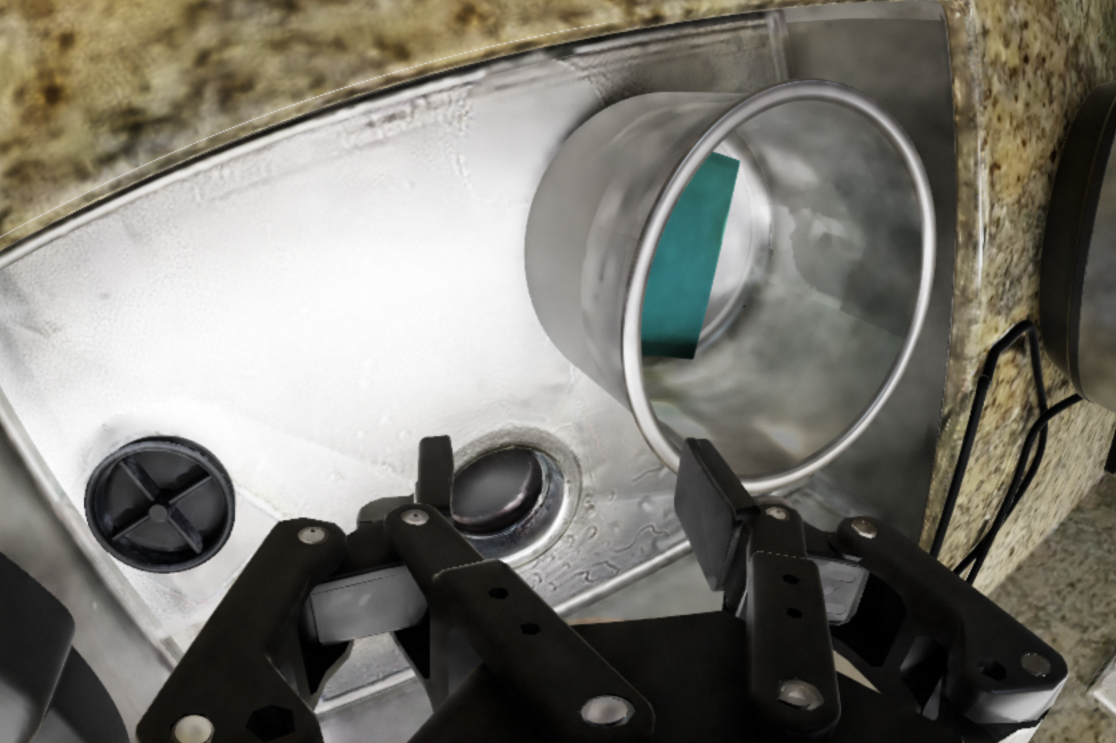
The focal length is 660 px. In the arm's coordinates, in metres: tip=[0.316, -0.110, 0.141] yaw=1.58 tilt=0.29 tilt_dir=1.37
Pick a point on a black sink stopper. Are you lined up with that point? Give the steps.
Black sink stopper: pixel (162, 494)
Where the gripper would land: (395, 274)
Error right in the image ~ -0.139 m
Error up in the image ~ -0.106 m
Image right, in the arm's axes = (cos(yaw), sin(yaw)) = (cos(1.58), sin(1.58)) = (-0.009, 1.000)
Image up, in the arm's axes = (-sin(yaw), cos(yaw)) = (-1.000, -0.009)
Move = error right * image right + error up * image up = -0.139 * (-0.009, 1.000) + (-0.106) * (-1.000, -0.009) = (0.107, -0.138) m
New position = tip + move = (0.316, -0.110) + (0.107, -0.138) = (0.423, -0.248) m
Distance to move = sqrt(0.107**2 + (-0.138)**2) = 0.175 m
Lined up (within 0.02 m)? 0.175 >= 0.02, so no
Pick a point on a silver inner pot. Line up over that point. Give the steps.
Silver inner pot: pixel (849, 299)
Where the gripper would land: (395, 274)
Error right in the image ~ 0.247 m
Error up in the image ~ 0.002 m
Image right, in the arm's axes = (cos(yaw), sin(yaw)) = (cos(1.58), sin(1.58)) = (-0.009, 1.000)
Image up, in the arm's axes = (-sin(yaw), cos(yaw)) = (-1.000, -0.009)
Move = error right * image right + error up * image up = 0.247 * (-0.009, 1.000) + 0.002 * (-1.000, -0.009) = (-0.004, 0.247) m
New position = tip + move = (0.316, -0.110) + (-0.004, 0.247) = (0.312, 0.137) m
Distance to move = sqrt((-0.004)**2 + 0.247**2) = 0.247 m
Lined up to begin with (within 0.02 m)? 0.247 >= 0.02, so no
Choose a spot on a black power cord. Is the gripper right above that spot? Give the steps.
Black power cord: pixel (1001, 518)
Where the gripper would land: (395, 274)
Error right in the image ~ 0.419 m
Error up in the image ~ -0.151 m
Image right, in the arm's axes = (cos(yaw), sin(yaw)) = (cos(1.58), sin(1.58)) = (-0.009, 1.000)
Image up, in the arm's axes = (-sin(yaw), cos(yaw)) = (-1.000, -0.009)
Move = error right * image right + error up * image up = 0.419 * (-0.009, 1.000) + (-0.151) * (-1.000, -0.009) = (0.147, 0.420) m
New position = tip + move = (0.316, -0.110) + (0.147, 0.420) = (0.463, 0.310) m
Distance to move = sqrt(0.147**2 + 0.420**2) = 0.445 m
Lined up (within 0.02 m)? 0.445 >= 0.02, so no
